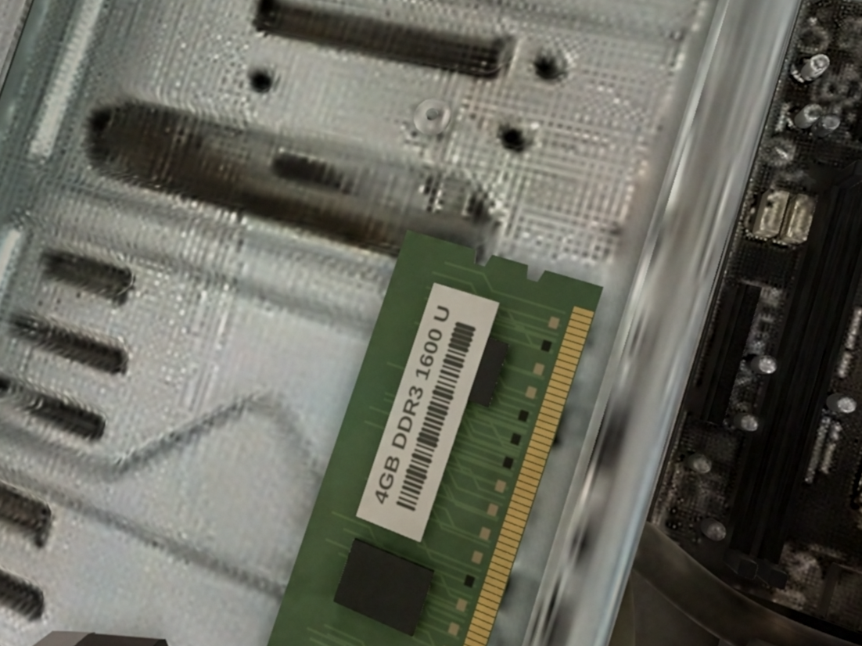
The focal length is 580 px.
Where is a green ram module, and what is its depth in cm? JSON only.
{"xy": [365, 595], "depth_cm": 8.4}
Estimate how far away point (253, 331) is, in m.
0.095
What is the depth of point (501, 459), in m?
0.083
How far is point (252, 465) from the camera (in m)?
0.092
